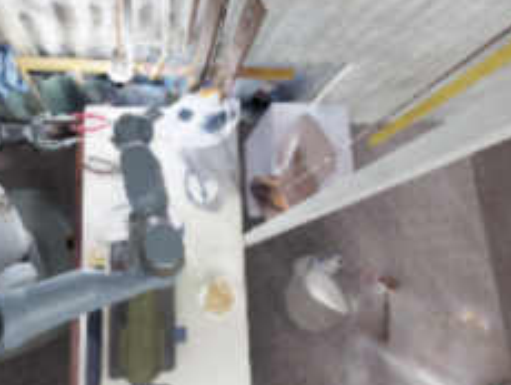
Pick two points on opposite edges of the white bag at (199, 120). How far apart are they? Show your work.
True size ≈ 15.0 cm
Opposite edges: (198, 95), (202, 146)
Apparent size = sqrt((202 - 198)^2 + (146 - 95)^2) = 51 px
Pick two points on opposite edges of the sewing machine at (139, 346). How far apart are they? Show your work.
True size ≈ 17.7 cm
Opposite edges: (109, 346), (175, 346)
Apparent size = 175 - 109 = 66 px
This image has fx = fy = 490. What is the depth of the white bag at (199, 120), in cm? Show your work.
Depth = focal length * true size / apparent size = 490 * 15.0 / 51 = 144.1 cm
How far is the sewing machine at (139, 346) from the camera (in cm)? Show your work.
Depth = focal length * true size / apparent size = 490 * 17.7 / 66 = 131.4 cm
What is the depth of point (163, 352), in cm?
139.6
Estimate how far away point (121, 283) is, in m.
1.00
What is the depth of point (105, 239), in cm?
142.6
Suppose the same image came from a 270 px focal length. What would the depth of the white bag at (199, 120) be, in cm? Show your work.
Depth = focal length * true size / apparent size = 270 * 15.0 / 51 = 79.4 cm
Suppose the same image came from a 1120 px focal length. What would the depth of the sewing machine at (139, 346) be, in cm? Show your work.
Depth = focal length * true size / apparent size = 1120 * 17.7 / 66 = 300.4 cm
